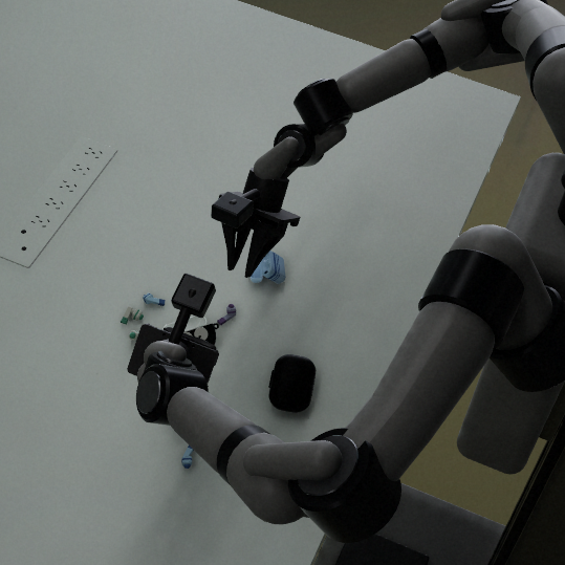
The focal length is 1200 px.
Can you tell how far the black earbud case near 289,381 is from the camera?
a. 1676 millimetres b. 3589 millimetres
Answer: a
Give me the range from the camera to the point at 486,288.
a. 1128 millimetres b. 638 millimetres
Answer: a
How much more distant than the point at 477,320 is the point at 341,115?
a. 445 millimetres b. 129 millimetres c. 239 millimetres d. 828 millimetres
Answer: a
